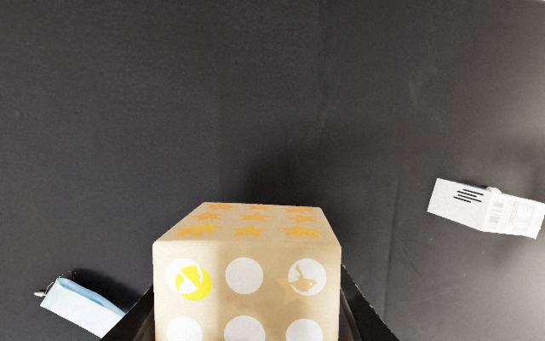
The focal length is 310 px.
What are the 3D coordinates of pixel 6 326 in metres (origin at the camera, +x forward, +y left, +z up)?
(0.220, 0.187, -0.109)

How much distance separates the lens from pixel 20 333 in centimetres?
22.5

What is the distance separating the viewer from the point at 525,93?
39.6 cm

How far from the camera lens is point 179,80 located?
233 mm

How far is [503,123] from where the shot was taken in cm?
39.1

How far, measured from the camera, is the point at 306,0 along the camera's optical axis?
25.9cm

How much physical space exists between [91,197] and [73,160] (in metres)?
0.028

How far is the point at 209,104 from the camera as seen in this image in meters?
0.245

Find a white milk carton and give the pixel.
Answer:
(487,202)

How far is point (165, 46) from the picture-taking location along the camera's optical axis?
22.5 cm

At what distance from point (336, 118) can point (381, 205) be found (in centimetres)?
11.1

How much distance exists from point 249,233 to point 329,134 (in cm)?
21.1

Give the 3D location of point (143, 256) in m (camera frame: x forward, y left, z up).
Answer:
(0.248, 0.102, -0.068)

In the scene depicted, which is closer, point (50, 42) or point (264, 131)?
point (50, 42)

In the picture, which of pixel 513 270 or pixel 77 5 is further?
pixel 513 270

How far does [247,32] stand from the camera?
0.246 metres

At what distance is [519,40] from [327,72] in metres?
0.269

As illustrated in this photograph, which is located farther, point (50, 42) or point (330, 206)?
point (330, 206)
